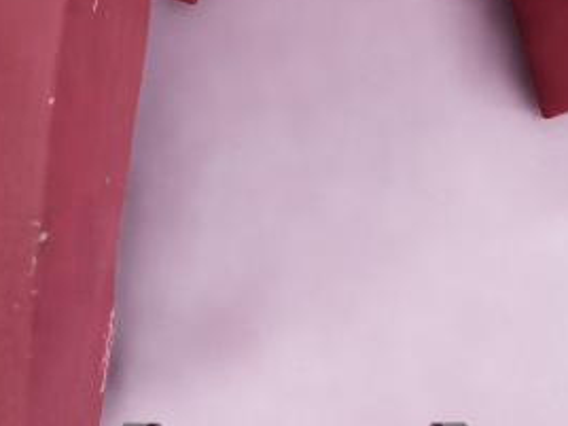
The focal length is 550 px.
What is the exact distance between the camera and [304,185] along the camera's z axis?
7.92 inches

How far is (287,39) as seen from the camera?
20.2 cm

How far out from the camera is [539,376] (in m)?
0.196

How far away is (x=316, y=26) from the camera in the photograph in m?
0.202

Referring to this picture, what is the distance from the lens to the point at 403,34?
20.0cm

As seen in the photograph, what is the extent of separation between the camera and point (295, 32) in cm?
20.2

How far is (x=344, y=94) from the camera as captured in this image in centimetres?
20.1

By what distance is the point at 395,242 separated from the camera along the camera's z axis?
199mm

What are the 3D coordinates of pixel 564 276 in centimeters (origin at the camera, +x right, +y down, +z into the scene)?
(10.4, 2.3, 19.6)

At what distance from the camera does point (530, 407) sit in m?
0.196
